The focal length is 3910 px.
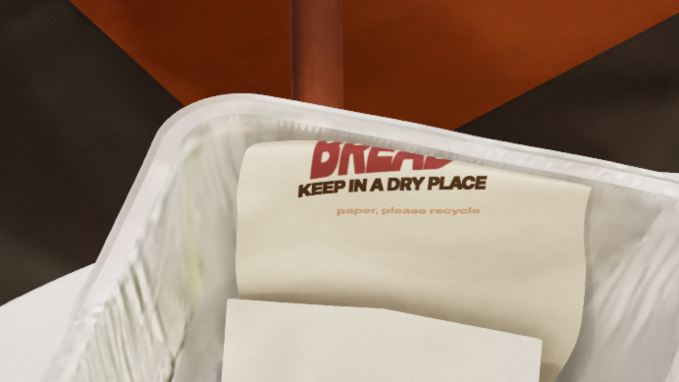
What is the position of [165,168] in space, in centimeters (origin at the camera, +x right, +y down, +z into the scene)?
(-7.5, -1.0, 167.8)

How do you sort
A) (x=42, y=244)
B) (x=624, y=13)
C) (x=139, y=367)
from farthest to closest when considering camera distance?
(x=624, y=13)
(x=42, y=244)
(x=139, y=367)

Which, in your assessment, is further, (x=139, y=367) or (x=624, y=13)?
(x=624, y=13)

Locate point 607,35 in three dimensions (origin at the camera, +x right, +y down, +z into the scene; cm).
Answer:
(20.9, -12.1, 304.2)

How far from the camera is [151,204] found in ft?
5.450

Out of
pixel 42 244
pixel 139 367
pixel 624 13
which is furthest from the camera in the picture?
pixel 624 13

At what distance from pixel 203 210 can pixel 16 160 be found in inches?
48.46

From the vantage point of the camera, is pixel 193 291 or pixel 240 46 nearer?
pixel 193 291

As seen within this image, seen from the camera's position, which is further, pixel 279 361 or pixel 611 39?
pixel 611 39

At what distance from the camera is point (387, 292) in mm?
1711

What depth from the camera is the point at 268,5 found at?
3060 millimetres

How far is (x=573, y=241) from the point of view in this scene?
1687mm

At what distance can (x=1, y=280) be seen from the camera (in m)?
2.832

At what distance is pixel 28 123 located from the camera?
9.697 ft

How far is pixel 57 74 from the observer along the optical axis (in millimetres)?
2997

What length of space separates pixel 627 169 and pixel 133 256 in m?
0.216

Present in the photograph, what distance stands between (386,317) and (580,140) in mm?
1271

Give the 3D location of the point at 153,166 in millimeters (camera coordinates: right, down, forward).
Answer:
(-80, -11, 1679)

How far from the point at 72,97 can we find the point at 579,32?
0.399 metres

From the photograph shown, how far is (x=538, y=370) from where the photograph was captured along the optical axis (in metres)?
1.682

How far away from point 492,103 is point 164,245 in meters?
1.324

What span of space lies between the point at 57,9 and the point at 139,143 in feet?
0.552

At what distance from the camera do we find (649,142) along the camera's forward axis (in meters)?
2.954
